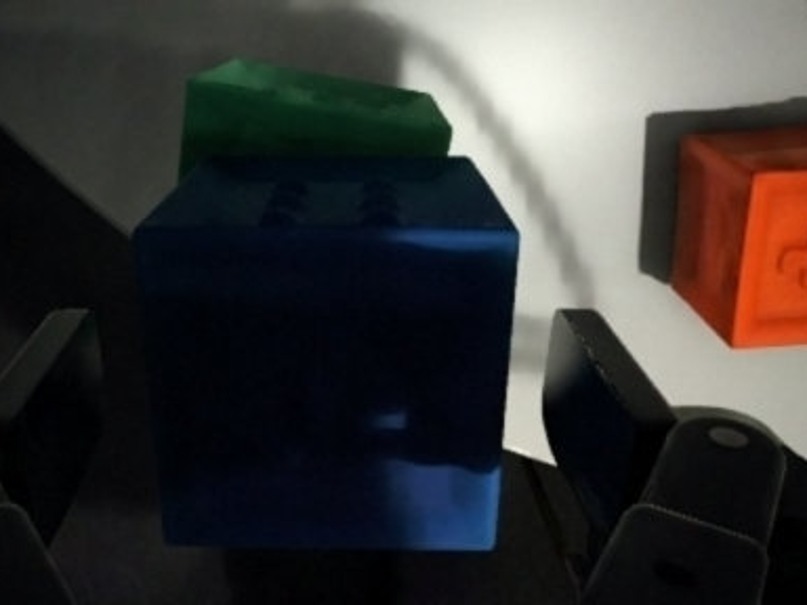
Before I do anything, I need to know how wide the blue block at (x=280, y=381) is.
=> 5 cm
